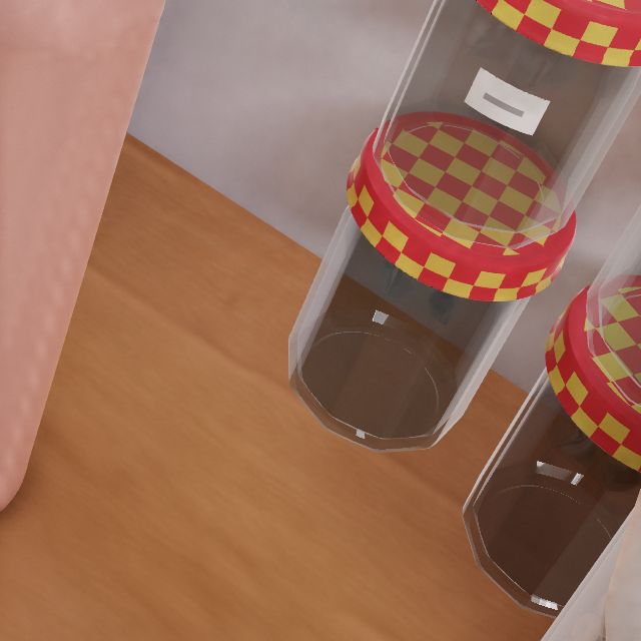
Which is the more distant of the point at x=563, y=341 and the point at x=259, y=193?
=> point at x=259, y=193
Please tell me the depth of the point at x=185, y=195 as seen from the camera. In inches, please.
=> 25.5
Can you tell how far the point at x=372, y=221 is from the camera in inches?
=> 20.5
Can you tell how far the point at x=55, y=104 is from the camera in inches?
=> 15.0
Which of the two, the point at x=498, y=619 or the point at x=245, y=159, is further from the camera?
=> point at x=245, y=159
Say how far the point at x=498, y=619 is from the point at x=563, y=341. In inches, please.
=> 4.2
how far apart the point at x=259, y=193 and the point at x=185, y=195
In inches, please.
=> 1.2
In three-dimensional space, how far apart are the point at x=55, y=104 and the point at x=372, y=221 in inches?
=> 6.3
